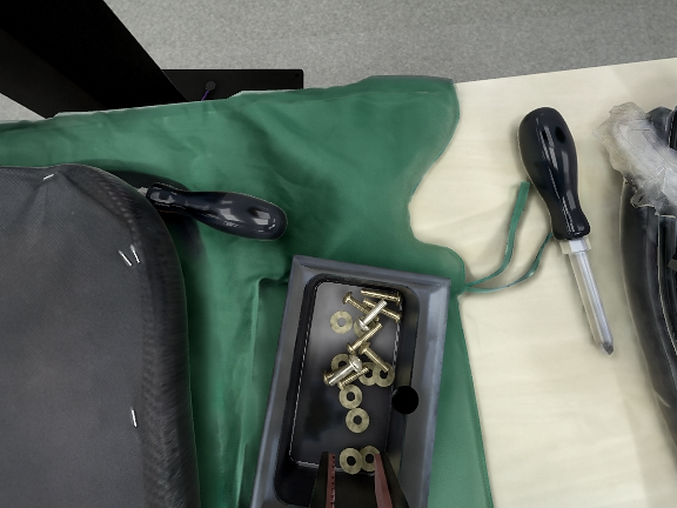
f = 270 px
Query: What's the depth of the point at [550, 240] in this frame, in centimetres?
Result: The point at [550, 240] sits 22.7 cm from the camera.
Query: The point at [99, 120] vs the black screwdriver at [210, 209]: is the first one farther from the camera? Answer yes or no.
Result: yes
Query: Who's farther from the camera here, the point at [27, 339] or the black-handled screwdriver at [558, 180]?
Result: Out of the point at [27, 339] and the black-handled screwdriver at [558, 180], the one further from the camera is the black-handled screwdriver at [558, 180].
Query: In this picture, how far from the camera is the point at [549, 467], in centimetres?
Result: The point at [549, 467] is at a depth of 20.7 cm.
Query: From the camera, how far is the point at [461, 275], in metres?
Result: The camera is separated from the point at [461, 275] by 0.216 m.
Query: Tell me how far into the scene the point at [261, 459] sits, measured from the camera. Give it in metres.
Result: In camera coordinates, the point at [261, 459] has a depth of 0.175 m.
